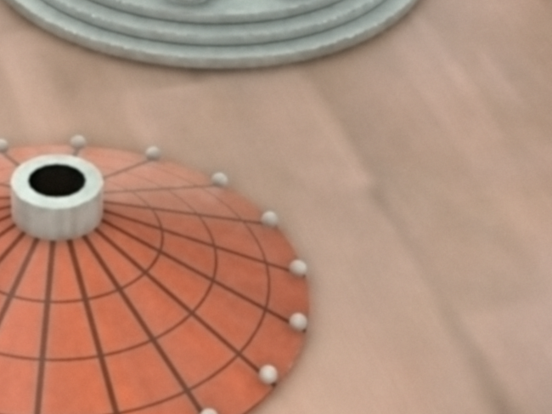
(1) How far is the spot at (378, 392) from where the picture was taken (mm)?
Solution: 758 millimeters
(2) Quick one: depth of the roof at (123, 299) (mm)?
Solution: 748 millimeters
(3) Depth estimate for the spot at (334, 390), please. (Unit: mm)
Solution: 757 millimeters
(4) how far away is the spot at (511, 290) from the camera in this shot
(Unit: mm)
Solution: 815 millimeters
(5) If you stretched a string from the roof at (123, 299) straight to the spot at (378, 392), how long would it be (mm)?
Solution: 106 millimeters
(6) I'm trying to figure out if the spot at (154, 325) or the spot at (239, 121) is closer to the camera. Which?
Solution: the spot at (154, 325)
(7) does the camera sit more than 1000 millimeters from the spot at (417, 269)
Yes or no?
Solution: no
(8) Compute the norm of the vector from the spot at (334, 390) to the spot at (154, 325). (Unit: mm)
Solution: 75 millimeters
